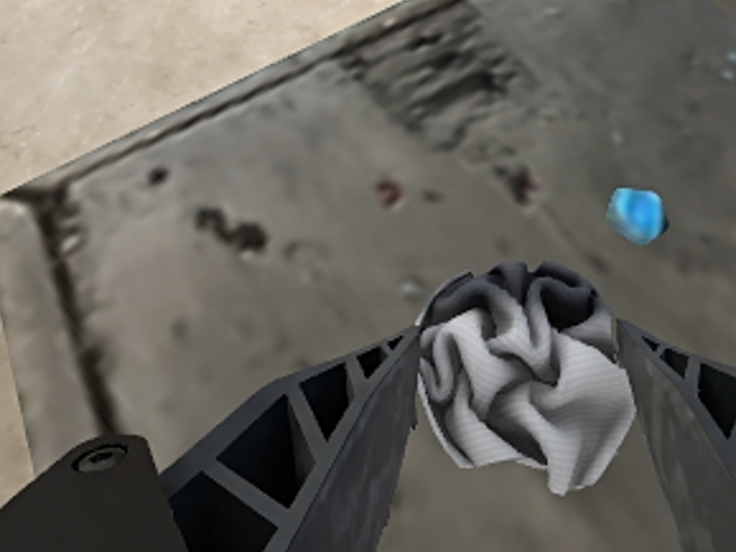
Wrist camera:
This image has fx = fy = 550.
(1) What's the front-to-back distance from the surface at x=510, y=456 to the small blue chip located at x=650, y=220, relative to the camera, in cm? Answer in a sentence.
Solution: Depth-wise, the small blue chip located at x=650, y=220 exceeds the surface at x=510, y=456 by 3 cm.
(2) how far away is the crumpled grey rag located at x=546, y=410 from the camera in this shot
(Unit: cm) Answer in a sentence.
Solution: Along the camera's viewing axis, the crumpled grey rag located at x=546, y=410 is 11 cm out.
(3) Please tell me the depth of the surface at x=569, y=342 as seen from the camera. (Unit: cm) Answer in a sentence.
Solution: In camera coordinates, the surface at x=569, y=342 has a depth of 11 cm.
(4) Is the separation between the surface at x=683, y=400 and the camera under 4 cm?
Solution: no
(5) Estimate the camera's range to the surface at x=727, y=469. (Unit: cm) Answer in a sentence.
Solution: Measured from the camera, the surface at x=727, y=469 is 6 cm away.
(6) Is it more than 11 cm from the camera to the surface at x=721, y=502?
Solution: no
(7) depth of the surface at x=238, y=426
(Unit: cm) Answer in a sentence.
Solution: In this image, the depth of the surface at x=238, y=426 is roughly 8 cm.
